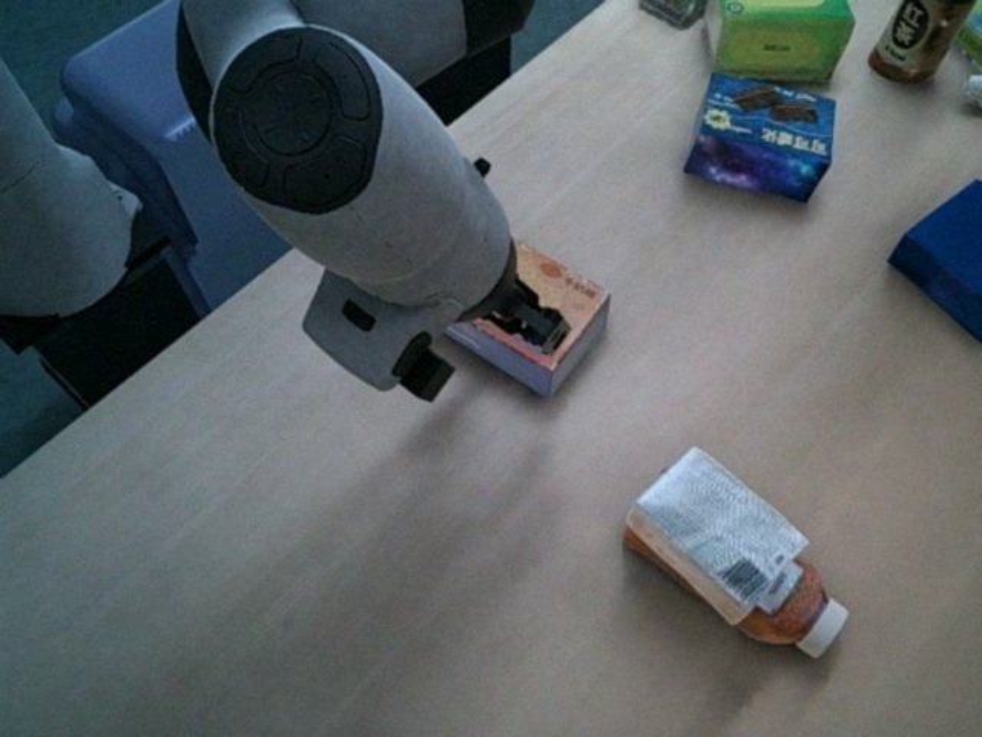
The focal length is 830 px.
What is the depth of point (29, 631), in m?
0.621
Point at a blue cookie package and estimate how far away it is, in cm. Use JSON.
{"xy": [755, 155], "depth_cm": 78.9}
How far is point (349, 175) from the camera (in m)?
0.316
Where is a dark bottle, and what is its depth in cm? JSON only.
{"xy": [921, 36], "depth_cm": 84.7}
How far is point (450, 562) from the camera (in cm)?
64.3
